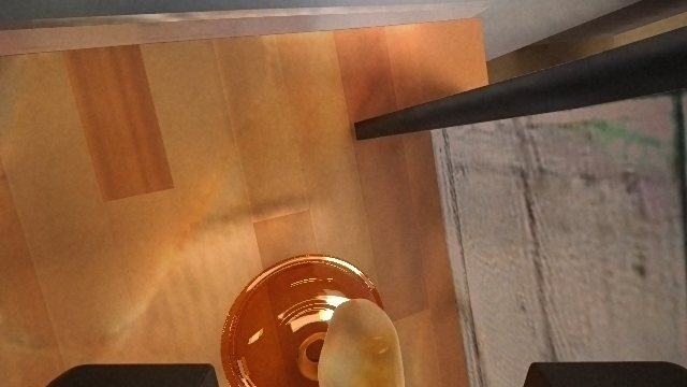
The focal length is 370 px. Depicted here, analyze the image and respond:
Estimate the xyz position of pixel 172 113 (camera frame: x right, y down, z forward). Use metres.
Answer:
(-0.078, -0.036, 0.166)

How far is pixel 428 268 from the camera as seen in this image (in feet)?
0.709

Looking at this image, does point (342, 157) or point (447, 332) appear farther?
point (447, 332)

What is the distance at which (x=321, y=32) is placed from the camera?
18.6 centimetres

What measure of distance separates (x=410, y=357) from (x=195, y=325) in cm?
12.2

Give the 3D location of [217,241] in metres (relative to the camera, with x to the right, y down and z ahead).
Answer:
(-0.061, 0.023, 0.176)

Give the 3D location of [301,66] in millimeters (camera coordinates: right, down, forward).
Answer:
(-21, -64, 184)

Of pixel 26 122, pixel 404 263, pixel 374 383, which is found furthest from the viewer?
pixel 404 263

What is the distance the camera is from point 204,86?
0.556 ft

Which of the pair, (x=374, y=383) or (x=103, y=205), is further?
(x=103, y=205)

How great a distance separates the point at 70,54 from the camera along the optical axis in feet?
0.498

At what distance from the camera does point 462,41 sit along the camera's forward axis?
214 mm

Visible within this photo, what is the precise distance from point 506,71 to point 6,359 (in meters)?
0.979

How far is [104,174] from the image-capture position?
6.24 inches

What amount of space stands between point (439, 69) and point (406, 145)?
4.9 centimetres

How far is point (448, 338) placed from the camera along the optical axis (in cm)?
22.4

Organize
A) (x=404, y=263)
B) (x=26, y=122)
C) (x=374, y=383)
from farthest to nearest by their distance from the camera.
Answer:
(x=404, y=263)
(x=26, y=122)
(x=374, y=383)

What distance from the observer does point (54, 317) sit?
15.6cm

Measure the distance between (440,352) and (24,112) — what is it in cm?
24.1

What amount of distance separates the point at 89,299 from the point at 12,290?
0.028 meters

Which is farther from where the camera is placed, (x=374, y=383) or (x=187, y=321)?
(x=187, y=321)

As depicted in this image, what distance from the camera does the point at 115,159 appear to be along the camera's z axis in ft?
0.523

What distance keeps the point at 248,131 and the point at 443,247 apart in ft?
0.426
